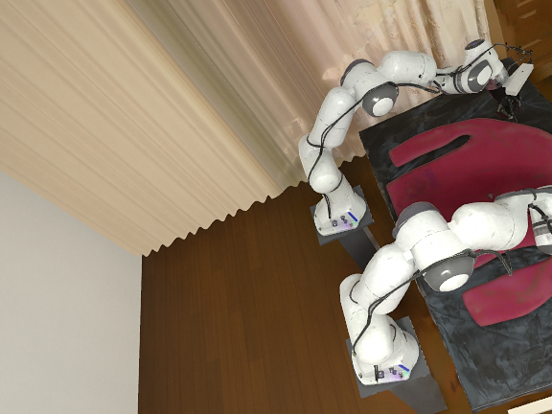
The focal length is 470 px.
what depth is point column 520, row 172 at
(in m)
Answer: roughly 1.62 m
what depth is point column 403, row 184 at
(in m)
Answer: roughly 1.83 m
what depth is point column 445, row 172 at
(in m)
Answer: roughly 1.77 m
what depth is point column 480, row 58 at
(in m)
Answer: roughly 1.51 m
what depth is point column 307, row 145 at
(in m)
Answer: roughly 1.61 m
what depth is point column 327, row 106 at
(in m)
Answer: roughly 1.45 m
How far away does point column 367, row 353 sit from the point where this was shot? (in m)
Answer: roughly 1.16 m
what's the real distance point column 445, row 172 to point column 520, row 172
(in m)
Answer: roughly 0.27 m
